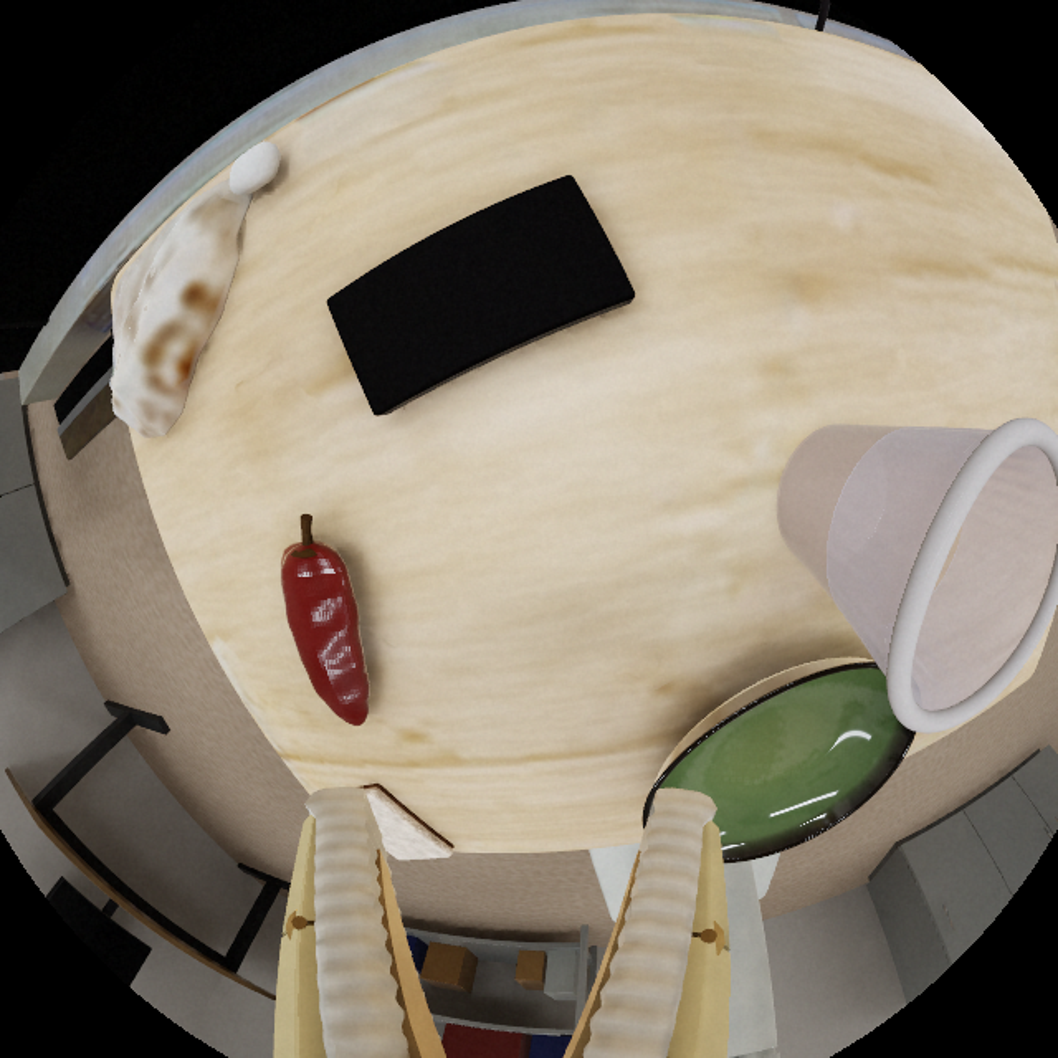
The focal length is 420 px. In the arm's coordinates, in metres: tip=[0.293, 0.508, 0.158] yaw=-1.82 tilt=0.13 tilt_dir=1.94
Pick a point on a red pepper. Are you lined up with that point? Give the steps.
Red pepper: at (339, 648)
Going straight down, the gripper lands at: (544, 608)
Gap right in the image ≈ -0.110 m
Gap up in the image ≈ -0.022 m
Image right, in the arm's axes = (cos(yaw), sin(yaw)) = (cos(-1.82), sin(-1.82)) = (-0.247, -0.969)
Image up, in the arm's axes = (-sin(yaw), cos(yaw)) = (0.969, -0.247)
Move = gap right · image right + gap up · image up = -0.110 · (-0.247, -0.969) + (-0.022) · (0.969, -0.247) = (0.006, 0.112) m
New position = tip + move = (0.293, 0.508) + (0.006, 0.112) = (0.299, 0.620) m
Length of the move = √(0.006² + 0.112²) = 0.112 m
Lined up (within 0.02 m)? 0.112 ≥ 0.02, so no
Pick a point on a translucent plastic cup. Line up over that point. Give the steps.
Translucent plastic cup: at (972, 594)
Going straight down, the gripper lands at: (544, 608)
Gap right in the image ≈ 0.191 m
Gap up in the image ≈ 0.048 m
Image right, in the arm's axes = (cos(yaw), sin(yaw)) = (cos(-1.82), sin(-1.82)) = (-0.247, -0.969)
Image up, in the arm's axes = (-sin(yaw), cos(yaw)) = (0.969, -0.247)
Move = gap right · image right + gap up · image up = 0.191 · (-0.247, -0.969) + 0.048 · (0.969, -0.247) = (-0.001, -0.197) m
New position = tip + move = (0.293, 0.508) + (-0.001, -0.197) = (0.292, 0.311) m
Length of the move = √((-0.001)² + (-0.197)²) = 0.197 m
Lined up before the move (within 0.02 m)? 0.197 ≥ 0.02, so no
